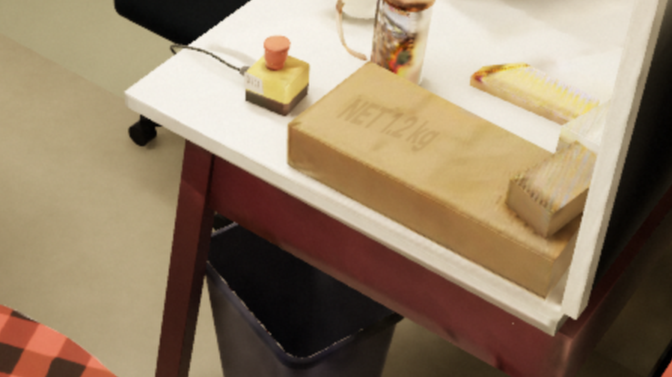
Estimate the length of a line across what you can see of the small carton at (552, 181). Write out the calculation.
Real size ≈ 8.9 cm
Edge pixels: (538, 163), (578, 215)
Apparent size = √((578 − 538)² + (215 − 163)²) = 66 px
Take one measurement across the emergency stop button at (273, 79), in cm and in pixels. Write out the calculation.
Real size ≈ 9.7 cm
Edge pixels: (252, 103), (295, 57)
Apparent size = √((295 − 252)² + (103 − 57)²) = 63 px
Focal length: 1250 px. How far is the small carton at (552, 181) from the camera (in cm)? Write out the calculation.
Depth = focal length × real size ÷ apparent size = 1250 × 8.9 ÷ 66 = 168.6 cm
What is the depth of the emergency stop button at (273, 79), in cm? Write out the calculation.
Depth = focal length × real size ÷ apparent size = 1250 × 9.7 ÷ 63 = 192.5 cm
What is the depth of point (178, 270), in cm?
212.5
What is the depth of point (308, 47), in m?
2.037
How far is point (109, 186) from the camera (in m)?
2.813
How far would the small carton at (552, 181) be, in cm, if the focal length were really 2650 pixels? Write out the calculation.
Depth = focal length × real size ÷ apparent size = 2650 × 8.9 ÷ 66 = 357.3 cm
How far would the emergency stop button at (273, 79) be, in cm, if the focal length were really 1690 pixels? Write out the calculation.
Depth = focal length × real size ÷ apparent size = 1690 × 9.7 ÷ 63 = 260.2 cm
